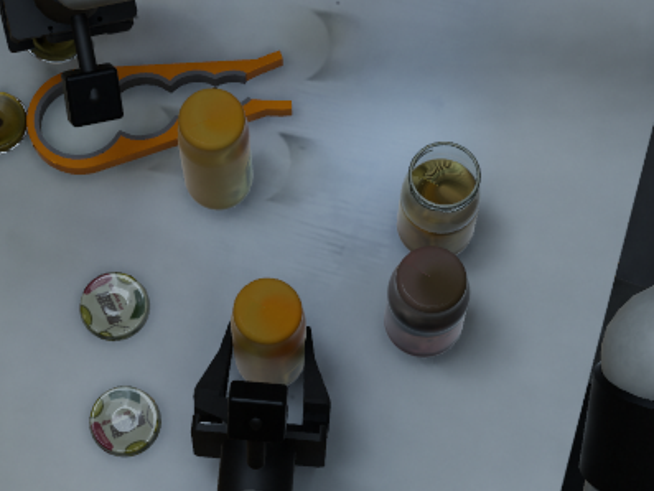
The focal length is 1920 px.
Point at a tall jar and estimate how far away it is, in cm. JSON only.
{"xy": [203, 147], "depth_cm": 147.4}
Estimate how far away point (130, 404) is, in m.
1.552
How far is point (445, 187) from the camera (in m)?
1.495
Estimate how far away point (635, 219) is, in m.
2.337
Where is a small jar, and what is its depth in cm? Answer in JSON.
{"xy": [419, 297], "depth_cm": 144.0}
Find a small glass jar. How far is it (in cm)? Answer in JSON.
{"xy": [443, 201], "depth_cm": 149.2}
